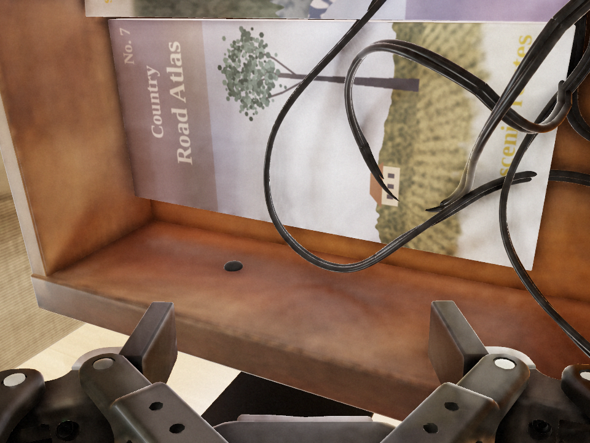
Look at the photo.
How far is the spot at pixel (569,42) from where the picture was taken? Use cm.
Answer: About 18.4 cm.
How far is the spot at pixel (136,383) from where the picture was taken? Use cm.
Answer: About 12.2 cm.
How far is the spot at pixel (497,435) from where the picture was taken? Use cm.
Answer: About 12.9 cm.
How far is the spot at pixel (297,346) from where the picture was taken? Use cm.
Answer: About 20.7 cm.
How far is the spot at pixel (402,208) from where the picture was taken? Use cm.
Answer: About 23.5 cm.
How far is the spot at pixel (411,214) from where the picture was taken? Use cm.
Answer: About 23.4 cm.
